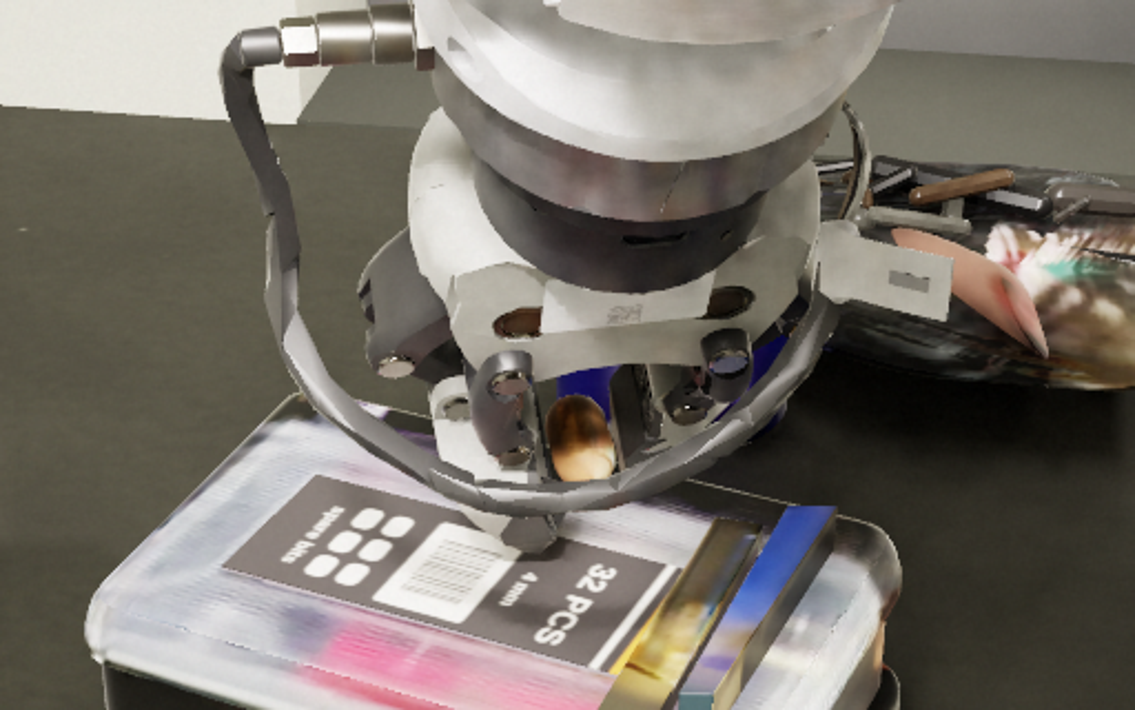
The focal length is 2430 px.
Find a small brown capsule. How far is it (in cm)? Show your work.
Pixel: (568, 435)
Edge pixels: (550, 446), (609, 431)
Size in pixels = sqrt((609 - 550)^2 + (446 - 431)^2) = 61 px
Physical size ≈ 1.4 cm
Distance from the camera = focal length * physical size / size in pixels = 2430 * 1.4 / 61 = 55.8 cm
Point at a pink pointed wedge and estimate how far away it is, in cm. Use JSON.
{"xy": [987, 296], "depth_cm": 72.2}
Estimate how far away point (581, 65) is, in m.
0.378
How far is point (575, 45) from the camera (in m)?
0.380
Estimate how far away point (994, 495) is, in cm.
67.3
